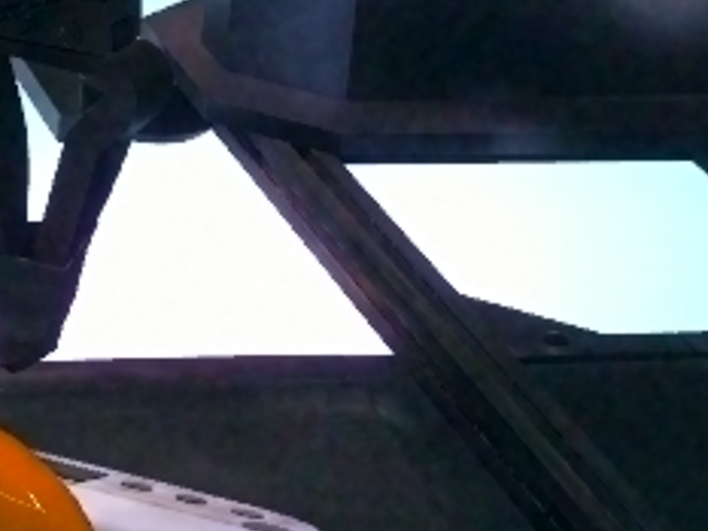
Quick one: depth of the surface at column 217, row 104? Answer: 100.9 centimetres or so.
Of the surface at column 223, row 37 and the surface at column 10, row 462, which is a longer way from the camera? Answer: That's the surface at column 223, row 37.
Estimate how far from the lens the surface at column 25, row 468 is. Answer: That's 63.7 centimetres.
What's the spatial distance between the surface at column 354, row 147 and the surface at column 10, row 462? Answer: Best guess: 37.4 centimetres.
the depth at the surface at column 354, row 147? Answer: Roughly 99.3 centimetres from the viewpoint.
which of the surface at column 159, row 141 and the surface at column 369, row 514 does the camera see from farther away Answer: I'd go with the surface at column 159, row 141.
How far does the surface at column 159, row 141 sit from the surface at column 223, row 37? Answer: About 4.4 centimetres apart.
